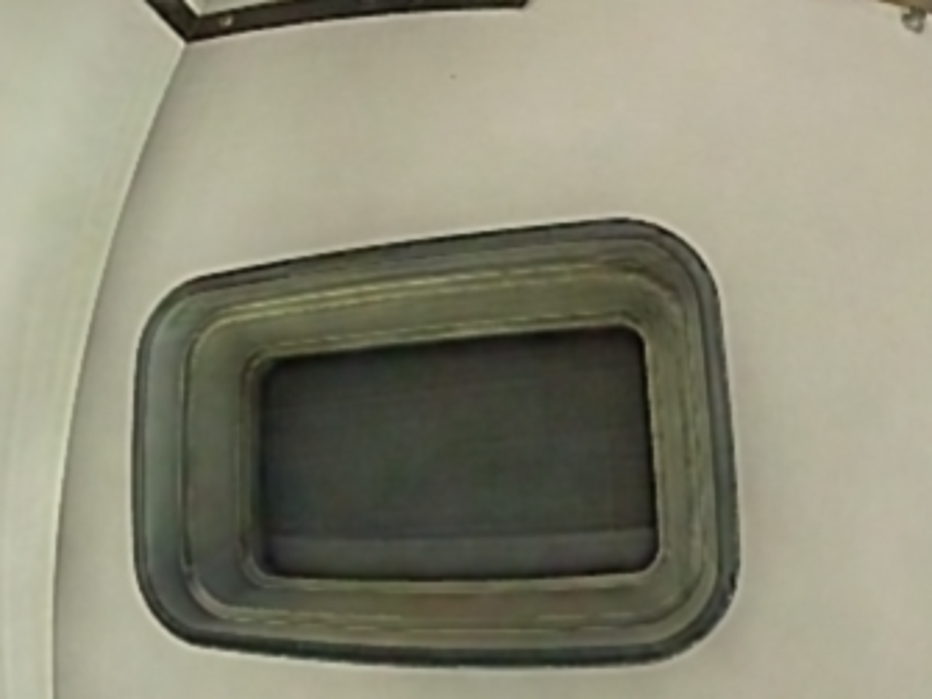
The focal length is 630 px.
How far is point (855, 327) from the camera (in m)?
0.20
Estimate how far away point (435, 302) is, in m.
0.18
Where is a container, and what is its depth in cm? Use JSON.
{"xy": [524, 522], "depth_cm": 20.3}
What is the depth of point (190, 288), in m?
0.17
